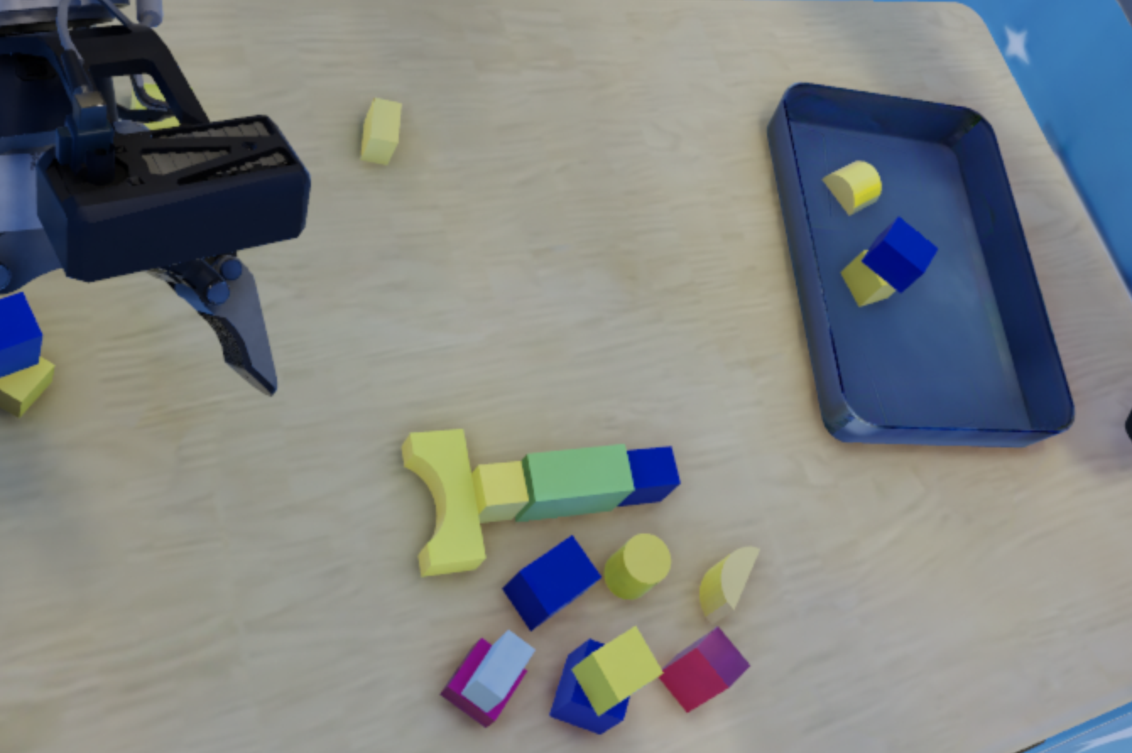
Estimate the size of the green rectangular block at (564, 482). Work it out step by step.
Actual span: about 6.1 cm
Endpoints: (525, 487), (631, 476)
Span in pixels = sqrt((631 - 525)^2 + (487 - 476)^2) = 107 px
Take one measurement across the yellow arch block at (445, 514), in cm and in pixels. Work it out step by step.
Actual span: about 7.7 cm
Endpoints: (432, 430), (454, 572)
Span in pixels = sqrt((454 - 432)^2 + (572 - 430)^2) = 144 px
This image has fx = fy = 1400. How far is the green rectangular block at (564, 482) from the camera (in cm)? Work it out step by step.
Depth = focal length * actual span / span in pixels = 1400 * 6.1 / 107 = 79.8 cm
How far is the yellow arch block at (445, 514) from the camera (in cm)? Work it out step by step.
Depth = focal length * actual span / span in pixels = 1400 * 7.7 / 144 = 74.9 cm
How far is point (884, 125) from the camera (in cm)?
107.9
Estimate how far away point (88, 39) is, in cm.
43.5
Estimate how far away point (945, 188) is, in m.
1.086
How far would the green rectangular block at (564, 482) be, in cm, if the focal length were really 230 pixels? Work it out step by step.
Depth = focal length * actual span / span in pixels = 230 * 6.1 / 107 = 13.1 cm
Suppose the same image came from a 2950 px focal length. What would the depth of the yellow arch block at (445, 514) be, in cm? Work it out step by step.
Depth = focal length * actual span / span in pixels = 2950 * 7.7 / 144 = 157.7 cm
